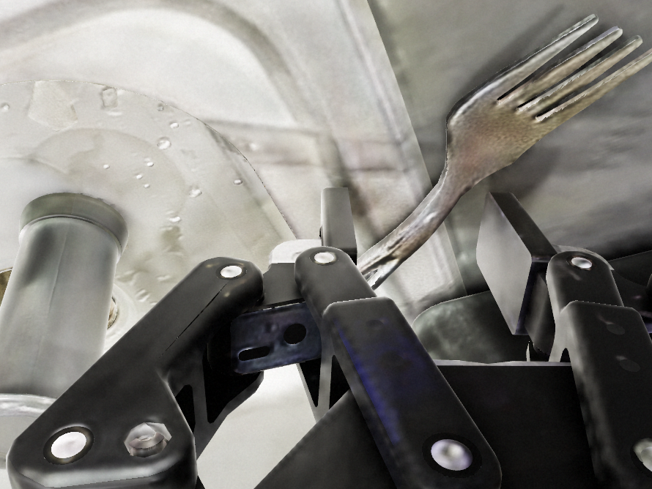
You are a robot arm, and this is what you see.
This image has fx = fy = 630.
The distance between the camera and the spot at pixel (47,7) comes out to 12.2 centimeters.
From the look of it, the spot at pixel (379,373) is 8.8 centimeters from the camera.
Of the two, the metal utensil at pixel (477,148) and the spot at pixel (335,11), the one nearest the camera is the spot at pixel (335,11).
